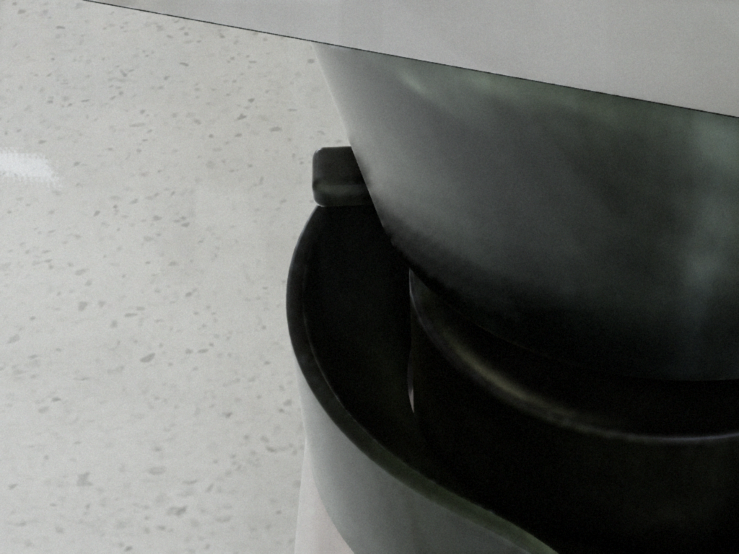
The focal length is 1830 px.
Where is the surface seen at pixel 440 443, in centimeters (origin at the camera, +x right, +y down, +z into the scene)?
(1.3, 3.0, 32.7)

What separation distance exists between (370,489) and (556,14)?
120 millimetres

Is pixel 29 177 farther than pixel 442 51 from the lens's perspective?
Yes

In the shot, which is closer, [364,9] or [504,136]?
[364,9]

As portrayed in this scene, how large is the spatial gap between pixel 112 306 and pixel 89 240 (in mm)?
39

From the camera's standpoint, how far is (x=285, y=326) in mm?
632

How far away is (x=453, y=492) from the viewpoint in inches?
12.45

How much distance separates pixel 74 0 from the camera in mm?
793

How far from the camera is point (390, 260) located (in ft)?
1.179

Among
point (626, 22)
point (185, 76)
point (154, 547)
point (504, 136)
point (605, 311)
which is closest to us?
point (626, 22)

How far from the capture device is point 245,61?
75.2 centimetres

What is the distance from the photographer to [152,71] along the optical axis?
75.0 cm

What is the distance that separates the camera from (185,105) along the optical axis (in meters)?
0.731

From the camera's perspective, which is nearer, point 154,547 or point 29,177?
point 154,547

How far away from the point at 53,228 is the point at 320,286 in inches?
13.98

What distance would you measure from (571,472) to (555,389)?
14 millimetres

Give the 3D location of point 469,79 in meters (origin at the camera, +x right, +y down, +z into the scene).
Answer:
(0.013, -0.026, 0.242)

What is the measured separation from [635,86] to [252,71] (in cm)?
54.8

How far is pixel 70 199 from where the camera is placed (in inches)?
27.16

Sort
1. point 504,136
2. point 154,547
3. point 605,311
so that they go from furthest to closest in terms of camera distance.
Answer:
point 154,547
point 605,311
point 504,136

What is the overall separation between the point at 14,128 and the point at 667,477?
47.6 centimetres

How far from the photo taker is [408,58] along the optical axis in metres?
0.218

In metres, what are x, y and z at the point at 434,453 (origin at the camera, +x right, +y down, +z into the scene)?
(0.012, 0.032, 0.332)
